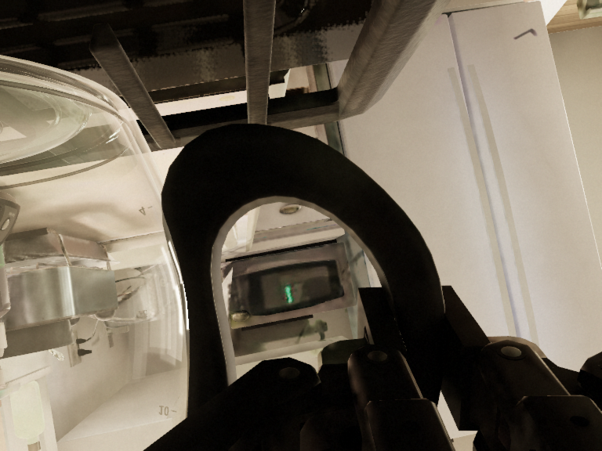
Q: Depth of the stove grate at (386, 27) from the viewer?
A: Maybe 22.1 centimeters.
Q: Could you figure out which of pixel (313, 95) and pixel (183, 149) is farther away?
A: I think pixel (313, 95).
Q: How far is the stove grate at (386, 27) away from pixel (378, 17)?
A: That's roughly 0.5 centimeters.
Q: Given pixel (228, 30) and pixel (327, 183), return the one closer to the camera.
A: Pretty sure it's pixel (327, 183).
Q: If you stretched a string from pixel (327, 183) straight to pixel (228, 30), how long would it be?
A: About 16.6 centimeters apart.
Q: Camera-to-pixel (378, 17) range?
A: 22.0 centimeters, roughly.
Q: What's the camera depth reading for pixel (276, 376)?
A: About 11.6 centimeters.
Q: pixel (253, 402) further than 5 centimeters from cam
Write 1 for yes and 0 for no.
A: 1
